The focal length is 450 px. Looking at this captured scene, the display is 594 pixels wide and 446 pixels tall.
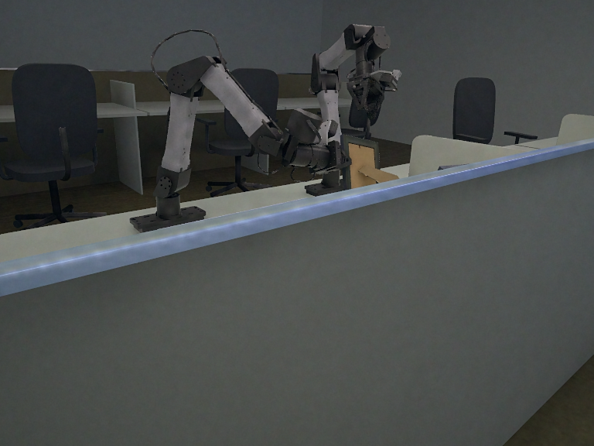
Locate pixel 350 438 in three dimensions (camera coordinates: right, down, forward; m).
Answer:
(0.099, 0.397, 0.823)

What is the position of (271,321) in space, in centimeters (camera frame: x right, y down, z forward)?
(-3.3, 13.1, 59.3)

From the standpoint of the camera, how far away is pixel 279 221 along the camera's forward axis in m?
0.544

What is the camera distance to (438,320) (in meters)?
0.910

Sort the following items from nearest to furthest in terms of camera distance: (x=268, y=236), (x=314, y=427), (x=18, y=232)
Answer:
(x=268, y=236)
(x=314, y=427)
(x=18, y=232)

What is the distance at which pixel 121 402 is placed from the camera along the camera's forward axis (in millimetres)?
481

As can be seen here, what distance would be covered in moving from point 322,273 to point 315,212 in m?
0.100

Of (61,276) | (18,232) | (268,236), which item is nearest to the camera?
(61,276)

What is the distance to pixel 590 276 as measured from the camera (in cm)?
157.6

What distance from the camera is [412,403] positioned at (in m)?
0.948

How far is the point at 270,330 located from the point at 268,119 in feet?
2.068

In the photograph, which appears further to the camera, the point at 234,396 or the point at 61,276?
the point at 234,396

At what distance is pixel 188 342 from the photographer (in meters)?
0.514

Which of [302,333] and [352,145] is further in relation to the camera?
[352,145]

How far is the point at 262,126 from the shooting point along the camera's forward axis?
1049mm

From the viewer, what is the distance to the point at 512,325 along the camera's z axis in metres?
1.207

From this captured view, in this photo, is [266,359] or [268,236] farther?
[266,359]

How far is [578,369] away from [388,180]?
140.8 cm

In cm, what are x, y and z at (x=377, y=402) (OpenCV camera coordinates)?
(15.2, 33.9, 84.6)

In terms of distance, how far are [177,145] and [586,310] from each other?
1.594 metres

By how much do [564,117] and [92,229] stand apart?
2559 millimetres

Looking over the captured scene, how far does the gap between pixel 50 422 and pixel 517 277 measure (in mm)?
1055

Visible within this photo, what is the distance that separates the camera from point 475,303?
1002 millimetres
